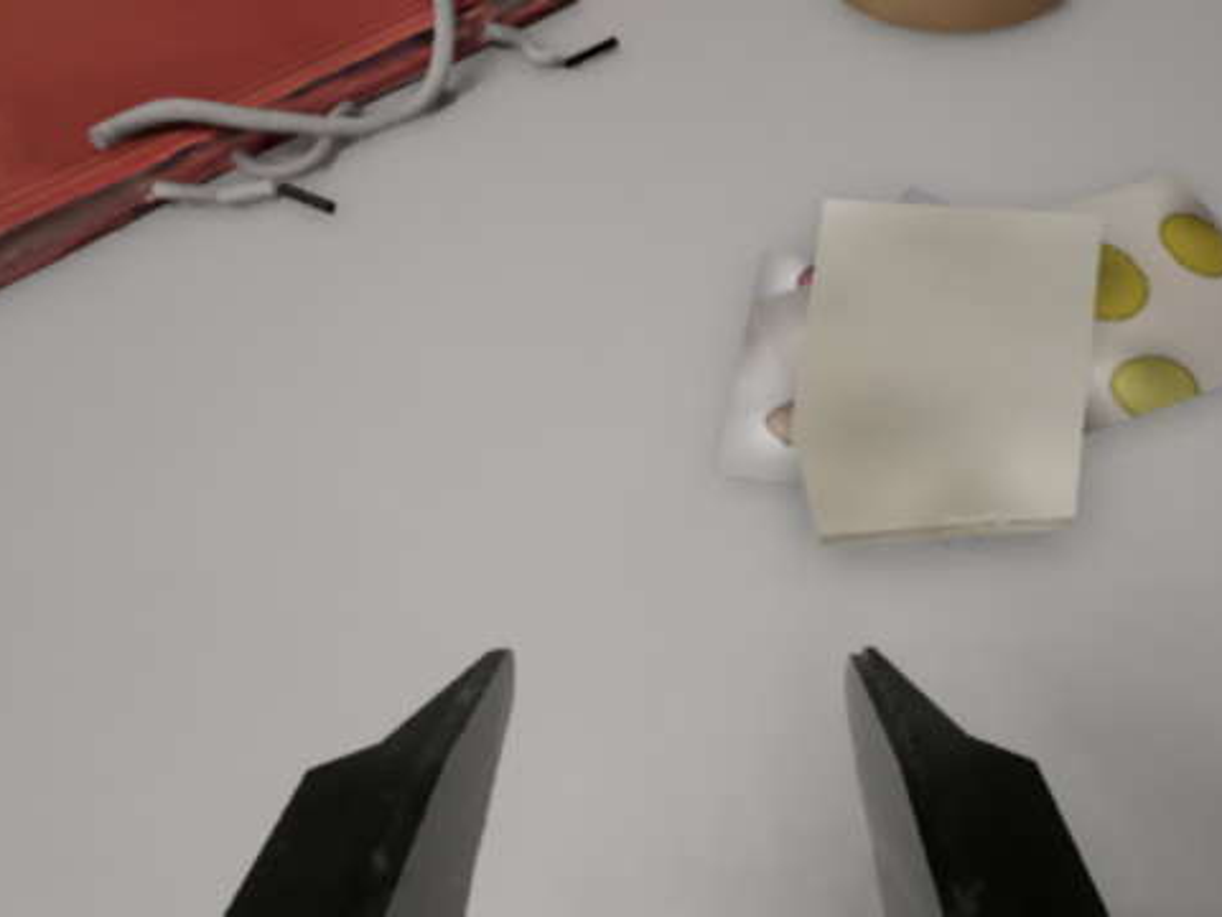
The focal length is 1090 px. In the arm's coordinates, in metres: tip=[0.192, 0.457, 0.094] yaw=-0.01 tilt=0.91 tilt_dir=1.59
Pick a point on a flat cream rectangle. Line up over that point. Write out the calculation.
Flat cream rectangle: at (925, 322)
Spot straight below the gripper: (716, 872)
Error right in the image ~ 0.057 m
Error up in the image ~ 0.134 m
Image right, in the arm's axes = (cos(yaw), sin(yaw)) = (cos(-0.01), sin(-0.01)) = (1.000, -0.010)
Image up, in the arm's axes = (-sin(yaw), cos(yaw)) = (0.010, 1.000)
Move = error right * image right + error up * image up = 0.057 * (1.000, -0.010) + 0.134 * (0.010, 1.000) = (0.058, 0.133) m
Goal = tip + move = (0.192, 0.457) + (0.058, 0.133) = (0.250, 0.590) m
Distance to move = sqrt(0.058**2 + 0.133**2) = 0.145 m
Lined up to begin with (within 0.02 m)? 0.145 >= 0.02, so no
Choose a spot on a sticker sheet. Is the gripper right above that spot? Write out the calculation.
Sticker sheet: at (759, 421)
Spot straight below the gripper: (716, 872)
Error right in the image ~ 0.012 m
Error up in the image ~ 0.110 m
Image right, in the arm's axes = (cos(yaw), sin(yaw)) = (cos(-0.01), sin(-0.01)) = (1.000, -0.010)
Image up, in the arm's axes = (-sin(yaw), cos(yaw)) = (0.010, 1.000)
Move = error right * image right + error up * image up = 0.012 * (1.000, -0.010) + 0.110 * (0.010, 1.000) = (0.013, 0.110) m
Goal = tip + move = (0.192, 0.457) + (0.013, 0.110) = (0.205, 0.567) m
Distance to move = sqrt(0.013**2 + 0.110**2) = 0.111 m
Lined up (within 0.02 m)? 0.111 >= 0.02, so no
